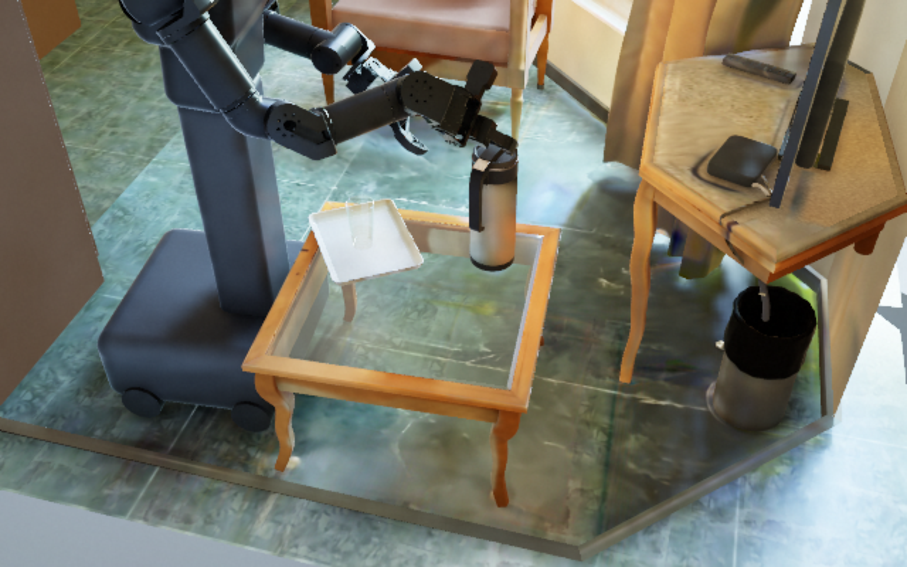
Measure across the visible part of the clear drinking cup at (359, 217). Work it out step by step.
True size ≈ 13.3 cm
Edge pixels: (359, 195), (359, 250)
Size in pixels = 250 - 195 = 55 px
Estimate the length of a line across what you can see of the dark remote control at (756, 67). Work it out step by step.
True size ≈ 18.0 cm
Edge pixels: (723, 58), (794, 79)
Size in pixels = √((794 - 723)² + (79 - 58)²) = 74 px
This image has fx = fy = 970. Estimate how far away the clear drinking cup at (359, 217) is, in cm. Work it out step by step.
Depth = focal length × true size / size in pixels = 970 × 13.3 / 55 = 234.6 cm
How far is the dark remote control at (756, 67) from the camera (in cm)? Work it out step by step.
Depth = focal length × true size / size in pixels = 970 × 18.0 / 74 = 235.9 cm
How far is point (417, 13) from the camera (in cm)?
318.9
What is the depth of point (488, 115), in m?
3.53
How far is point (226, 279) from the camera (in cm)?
227.7
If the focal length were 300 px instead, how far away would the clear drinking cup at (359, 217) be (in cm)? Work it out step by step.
Depth = focal length × true size / size in pixels = 300 × 13.3 / 55 = 72.5 cm
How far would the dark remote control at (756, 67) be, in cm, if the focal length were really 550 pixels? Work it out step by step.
Depth = focal length × true size / size in pixels = 550 × 18.0 / 74 = 133.8 cm
